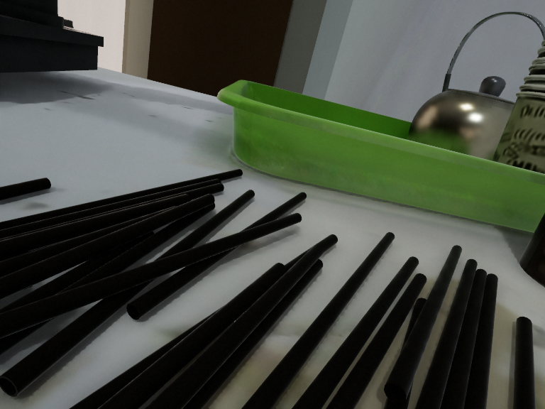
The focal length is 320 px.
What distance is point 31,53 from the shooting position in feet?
0.780

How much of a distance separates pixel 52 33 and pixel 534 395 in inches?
13.65

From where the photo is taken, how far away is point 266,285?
0.084 metres

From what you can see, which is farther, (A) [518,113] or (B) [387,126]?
(B) [387,126]

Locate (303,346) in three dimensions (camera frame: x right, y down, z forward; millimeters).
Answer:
(7, 32, 71)

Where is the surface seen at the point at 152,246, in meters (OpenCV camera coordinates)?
(-0.036, 0.013, 0.095)

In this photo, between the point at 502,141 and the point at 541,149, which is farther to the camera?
the point at 502,141

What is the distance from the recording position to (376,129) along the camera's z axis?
43.8cm

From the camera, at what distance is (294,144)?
183mm

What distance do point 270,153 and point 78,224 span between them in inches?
4.66

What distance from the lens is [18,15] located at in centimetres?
22.9

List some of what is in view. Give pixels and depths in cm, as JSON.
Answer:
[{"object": "black straw", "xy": [128, 280], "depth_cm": 7.3}, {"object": "green plastic tray", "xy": [338, 144], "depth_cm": 18.2}]

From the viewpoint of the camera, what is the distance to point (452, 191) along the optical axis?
20.0 centimetres

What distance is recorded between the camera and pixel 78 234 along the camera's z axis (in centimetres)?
8.8

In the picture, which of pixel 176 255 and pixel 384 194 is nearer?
pixel 176 255

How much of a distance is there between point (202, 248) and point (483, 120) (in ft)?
1.080

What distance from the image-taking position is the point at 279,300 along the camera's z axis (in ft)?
0.267

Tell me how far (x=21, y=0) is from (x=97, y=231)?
0.249 metres
